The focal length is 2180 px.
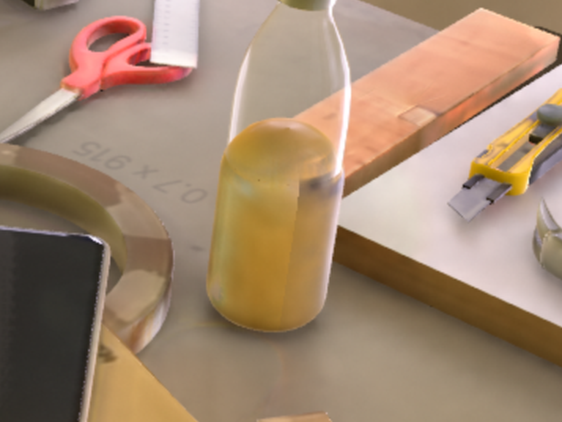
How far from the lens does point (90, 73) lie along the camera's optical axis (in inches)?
50.23

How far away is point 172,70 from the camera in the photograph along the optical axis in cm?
129.4

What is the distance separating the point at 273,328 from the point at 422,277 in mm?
90

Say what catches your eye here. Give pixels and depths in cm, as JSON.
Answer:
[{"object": "red handled scissors", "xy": [74, 88], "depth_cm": 125.8}, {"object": "steel ruler", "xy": [173, 51], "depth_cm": 131.2}, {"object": "black phone", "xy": [13, 355], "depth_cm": 89.6}, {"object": "orange bottle", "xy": [273, 192], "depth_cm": 103.0}, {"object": "flat brown ring", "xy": [109, 216], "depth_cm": 111.5}]

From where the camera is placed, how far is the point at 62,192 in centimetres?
114.1

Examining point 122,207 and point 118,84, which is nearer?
point 122,207

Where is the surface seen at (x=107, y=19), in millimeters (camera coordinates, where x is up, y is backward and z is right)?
(118, -1342, -107)

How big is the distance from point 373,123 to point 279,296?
0.216 meters

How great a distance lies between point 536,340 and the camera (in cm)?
108.1

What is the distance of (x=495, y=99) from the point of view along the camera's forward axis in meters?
1.327

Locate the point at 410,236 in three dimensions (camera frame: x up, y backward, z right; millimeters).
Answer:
(-13, -1128, 67)

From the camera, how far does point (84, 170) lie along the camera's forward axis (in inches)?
45.31

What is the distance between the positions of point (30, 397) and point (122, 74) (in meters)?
0.439

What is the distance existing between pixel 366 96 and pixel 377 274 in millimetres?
178

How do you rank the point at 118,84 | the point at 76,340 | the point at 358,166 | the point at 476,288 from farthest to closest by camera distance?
the point at 118,84 > the point at 358,166 > the point at 476,288 > the point at 76,340

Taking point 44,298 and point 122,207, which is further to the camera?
point 122,207

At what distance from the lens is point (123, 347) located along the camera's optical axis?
92.6 cm

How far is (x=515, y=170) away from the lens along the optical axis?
1174mm
